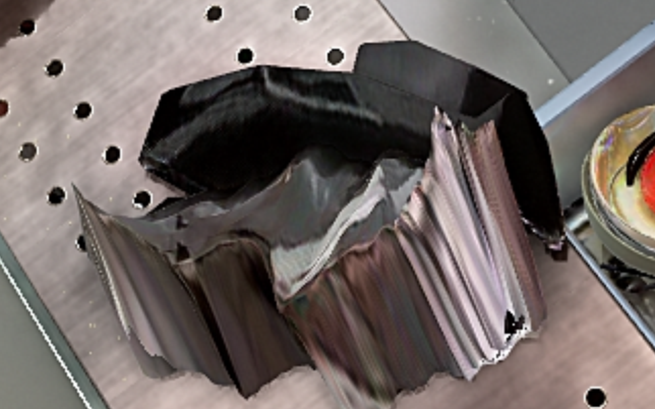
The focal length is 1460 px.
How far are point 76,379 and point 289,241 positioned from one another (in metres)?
0.146

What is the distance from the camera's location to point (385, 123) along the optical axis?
856 mm

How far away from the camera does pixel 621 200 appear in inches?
54.48

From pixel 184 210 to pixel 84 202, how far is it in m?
0.058

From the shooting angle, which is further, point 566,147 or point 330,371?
point 566,147

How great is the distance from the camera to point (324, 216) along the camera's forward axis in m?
0.829

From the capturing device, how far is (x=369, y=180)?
82.7cm

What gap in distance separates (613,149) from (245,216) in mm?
641

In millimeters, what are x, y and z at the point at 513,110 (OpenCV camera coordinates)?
(107, -54, 841)

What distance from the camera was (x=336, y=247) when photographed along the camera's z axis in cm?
80.7

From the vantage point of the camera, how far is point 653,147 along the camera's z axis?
141.1cm

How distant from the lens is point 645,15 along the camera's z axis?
6.121 ft

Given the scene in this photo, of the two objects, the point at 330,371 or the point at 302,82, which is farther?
the point at 302,82

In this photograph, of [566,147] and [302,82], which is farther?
[566,147]

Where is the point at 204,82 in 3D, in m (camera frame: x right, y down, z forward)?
(-0.075, -0.074, 0.888)

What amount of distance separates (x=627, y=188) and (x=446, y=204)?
0.643 metres

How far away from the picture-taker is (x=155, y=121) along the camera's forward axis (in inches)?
34.97
